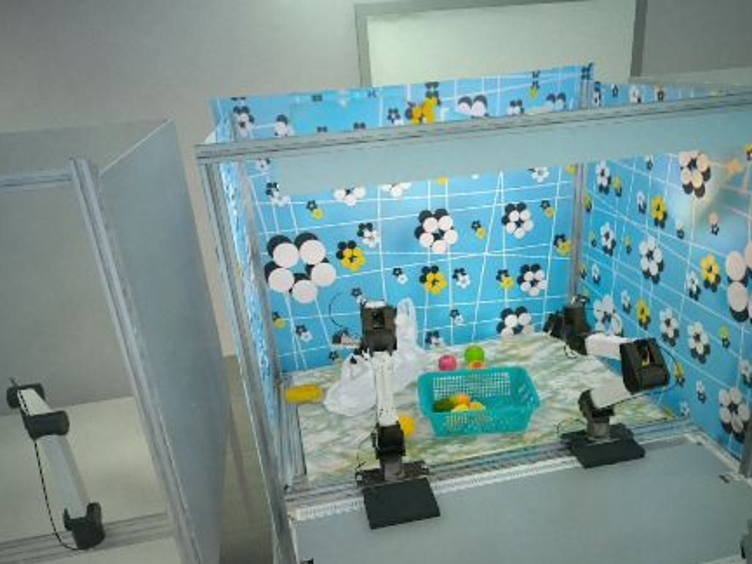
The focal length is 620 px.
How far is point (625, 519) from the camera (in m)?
1.523
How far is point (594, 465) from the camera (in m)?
1.710
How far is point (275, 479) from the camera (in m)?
1.328
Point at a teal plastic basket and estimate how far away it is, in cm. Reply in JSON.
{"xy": [425, 387], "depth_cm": 203.9}
